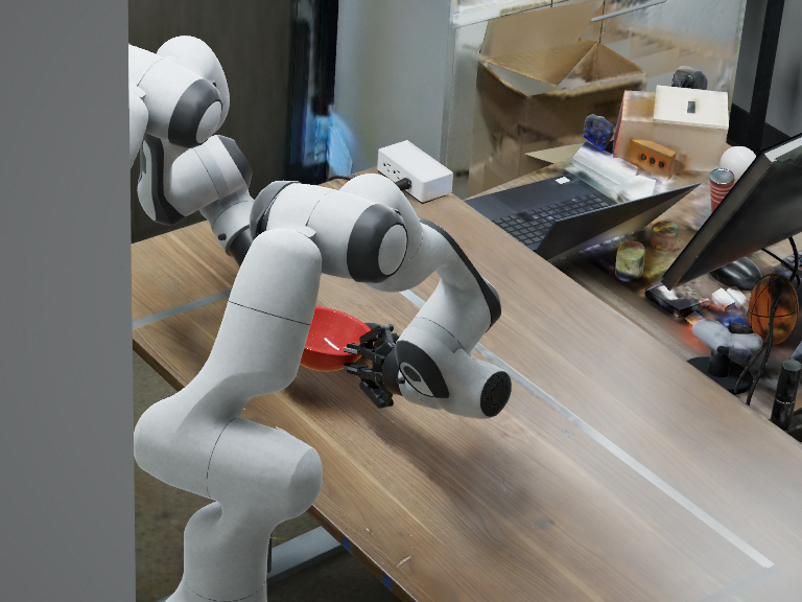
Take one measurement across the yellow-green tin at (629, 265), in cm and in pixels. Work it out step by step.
True size ≈ 7.8 cm
Opposite edges: (628, 281), (632, 241)
Size in pixels = √((632 − 628)² + (281 − 241)²) = 40 px
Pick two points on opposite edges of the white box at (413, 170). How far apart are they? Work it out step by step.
True size ≈ 15.3 cm
Opposite edges: (381, 148), (446, 194)
Size in pixels = √((446 − 381)² + (194 − 148)²) = 80 px
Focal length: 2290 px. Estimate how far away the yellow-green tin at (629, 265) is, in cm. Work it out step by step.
Distance = focal length × true size ÷ size in pixels = 2290 × 7.8 ÷ 40 = 446.6 cm
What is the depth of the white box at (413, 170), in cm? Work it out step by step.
Distance = focal length × true size ÷ size in pixels = 2290 × 15.3 ÷ 80 = 438.0 cm
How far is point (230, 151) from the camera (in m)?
3.676
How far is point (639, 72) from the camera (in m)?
5.244
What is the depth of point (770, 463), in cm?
356.4
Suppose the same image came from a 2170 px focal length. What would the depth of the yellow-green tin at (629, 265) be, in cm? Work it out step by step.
Distance = focal length × true size ÷ size in pixels = 2170 × 7.8 ÷ 40 = 423.1 cm
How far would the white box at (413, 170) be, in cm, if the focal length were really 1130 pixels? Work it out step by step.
Distance = focal length × true size ÷ size in pixels = 1130 × 15.3 ÷ 80 = 216.1 cm
